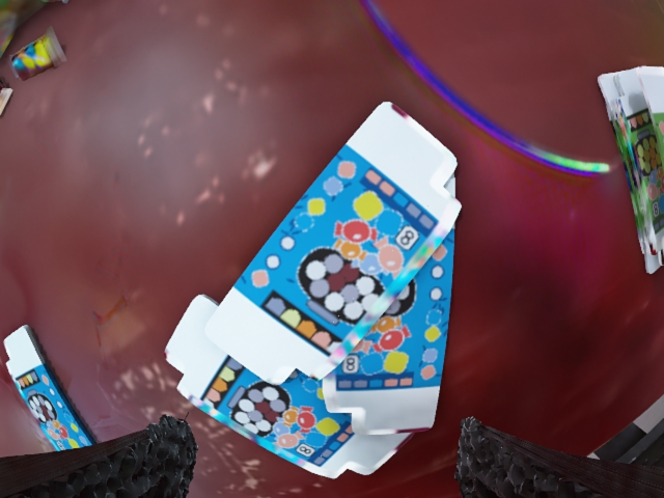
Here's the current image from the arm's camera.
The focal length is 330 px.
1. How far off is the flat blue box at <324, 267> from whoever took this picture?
0.138 m
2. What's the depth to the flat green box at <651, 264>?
0.142 m
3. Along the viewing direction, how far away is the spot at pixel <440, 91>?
0.136 m
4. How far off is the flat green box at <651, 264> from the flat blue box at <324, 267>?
0.216 m
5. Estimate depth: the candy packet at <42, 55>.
0.117 m
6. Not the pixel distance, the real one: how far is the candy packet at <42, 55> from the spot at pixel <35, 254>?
0.126 m
